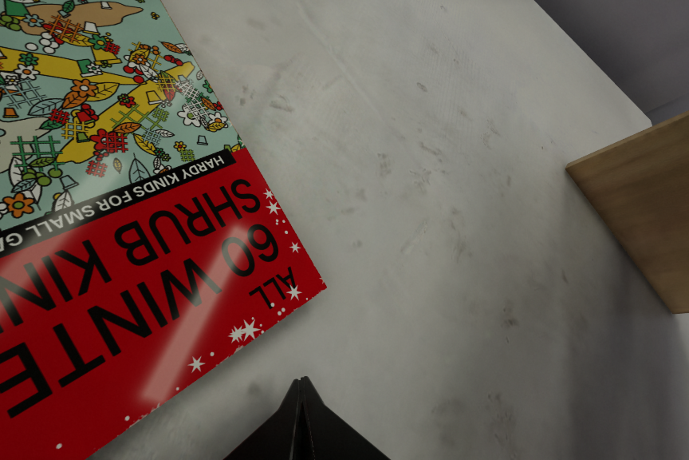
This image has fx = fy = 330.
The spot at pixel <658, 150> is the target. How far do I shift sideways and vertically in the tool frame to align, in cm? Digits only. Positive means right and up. 31.7, 15.7
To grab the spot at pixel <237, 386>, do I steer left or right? left
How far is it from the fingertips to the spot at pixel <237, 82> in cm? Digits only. 16.9
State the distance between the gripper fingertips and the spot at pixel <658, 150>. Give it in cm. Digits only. 38.5
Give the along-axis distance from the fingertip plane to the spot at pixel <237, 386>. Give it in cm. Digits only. 1.2
